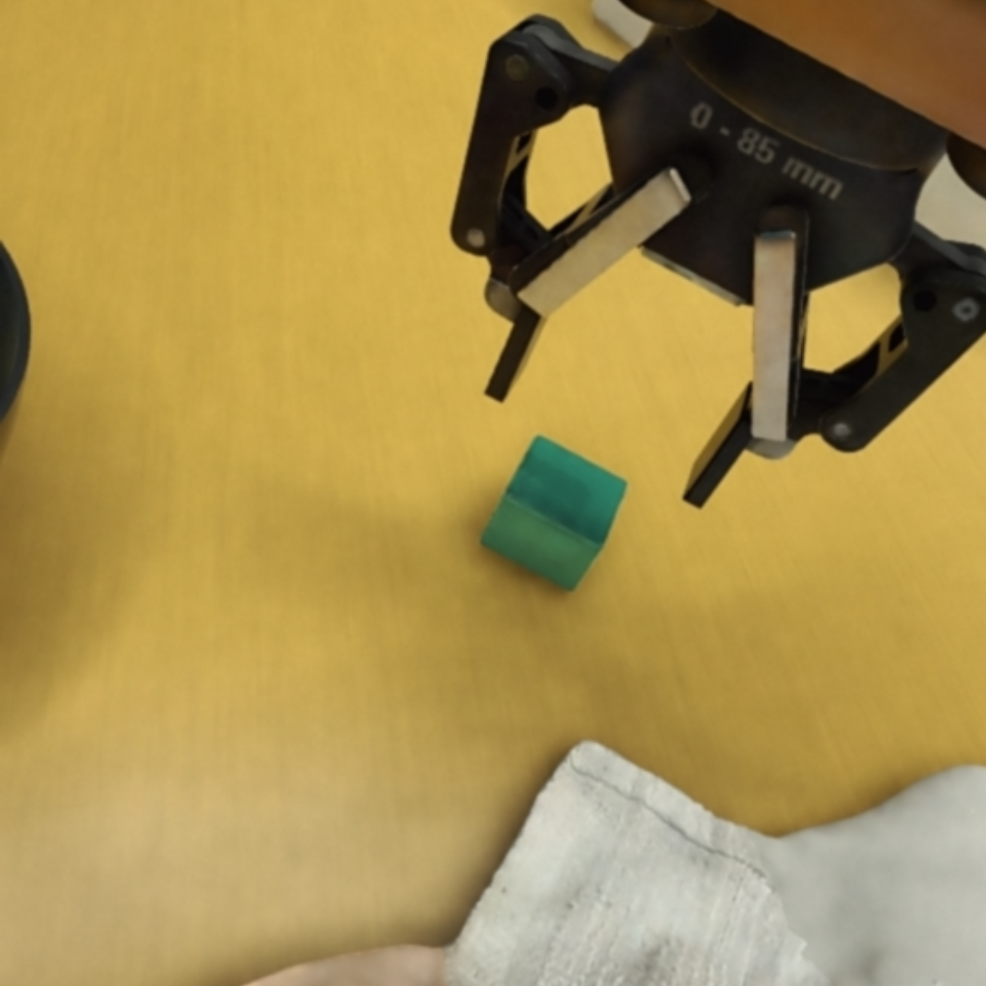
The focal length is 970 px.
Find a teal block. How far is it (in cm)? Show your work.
Location: (544, 529)
Opposite edges: (527, 569), (585, 459)
Apparent size = sqrt((585 - 527)^2 + (569 - 459)^2) = 124 px
Real size ≈ 4.4 cm
Depth = focal length * real size / apparent size = 970 * 4.4 / 124 = 34.4 cm
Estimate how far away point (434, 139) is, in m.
0.514
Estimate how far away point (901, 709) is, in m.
0.361
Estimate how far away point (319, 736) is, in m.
0.268
